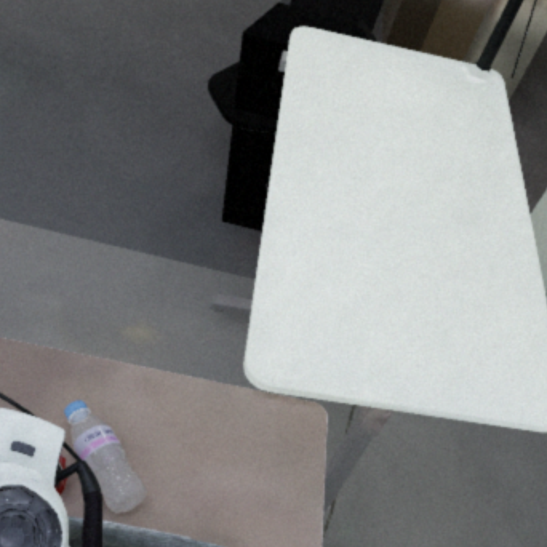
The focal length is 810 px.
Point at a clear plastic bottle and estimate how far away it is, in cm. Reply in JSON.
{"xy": [131, 490], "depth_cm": 102.9}
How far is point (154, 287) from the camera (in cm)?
251.5
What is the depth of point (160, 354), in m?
2.35
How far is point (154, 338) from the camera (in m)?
2.39
